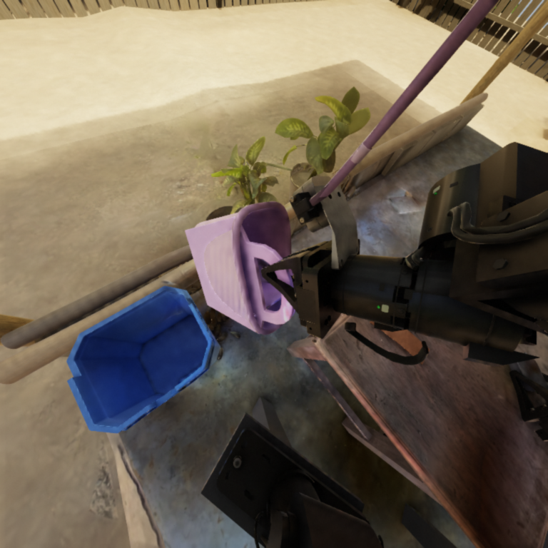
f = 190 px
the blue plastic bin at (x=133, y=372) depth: 25.8 inches
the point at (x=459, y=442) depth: 12.6 inches
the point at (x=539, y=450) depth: 13.0 inches
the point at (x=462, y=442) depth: 12.6 inches
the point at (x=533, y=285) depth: 2.5 inches
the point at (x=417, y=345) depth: 14.7 inches
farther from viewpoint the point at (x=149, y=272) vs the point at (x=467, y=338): the point at (x=149, y=272)
